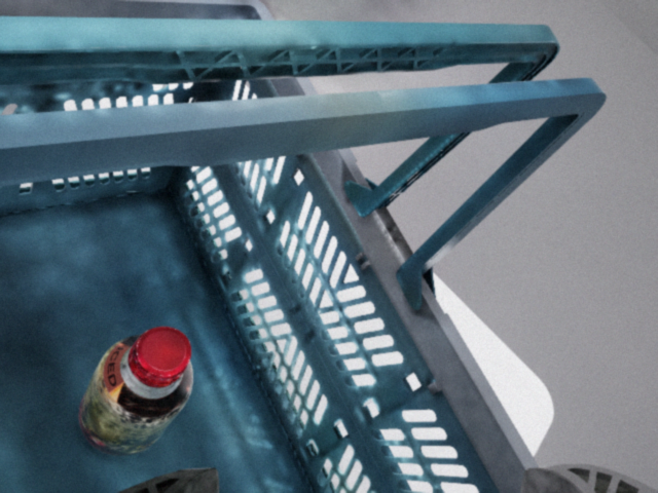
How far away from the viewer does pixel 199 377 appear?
0.57 metres

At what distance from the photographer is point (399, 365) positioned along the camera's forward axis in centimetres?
44.4

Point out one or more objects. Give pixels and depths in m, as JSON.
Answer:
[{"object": "red capped bottle", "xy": [113, 400], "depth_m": 0.432}, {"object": "dark teal crate", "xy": [107, 256], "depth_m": 0.588}]

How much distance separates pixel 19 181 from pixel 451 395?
316mm

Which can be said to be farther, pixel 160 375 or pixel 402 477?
pixel 402 477

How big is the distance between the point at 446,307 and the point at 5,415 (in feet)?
1.53

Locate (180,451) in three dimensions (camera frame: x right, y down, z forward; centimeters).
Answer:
(-11.9, 16.4, 52.7)

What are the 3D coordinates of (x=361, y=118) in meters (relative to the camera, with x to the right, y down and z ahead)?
(0.010, -0.040, 0.208)

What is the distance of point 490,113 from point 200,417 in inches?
15.43

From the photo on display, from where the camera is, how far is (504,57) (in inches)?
11.79

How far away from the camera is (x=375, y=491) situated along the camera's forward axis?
0.49 metres

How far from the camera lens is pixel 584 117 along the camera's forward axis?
313mm

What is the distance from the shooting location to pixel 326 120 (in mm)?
199

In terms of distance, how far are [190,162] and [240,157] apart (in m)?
0.02

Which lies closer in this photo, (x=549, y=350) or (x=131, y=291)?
(x=131, y=291)

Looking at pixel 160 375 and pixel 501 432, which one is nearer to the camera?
pixel 501 432

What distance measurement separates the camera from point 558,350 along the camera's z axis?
1.98 m

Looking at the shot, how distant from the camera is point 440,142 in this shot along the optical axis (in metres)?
0.38
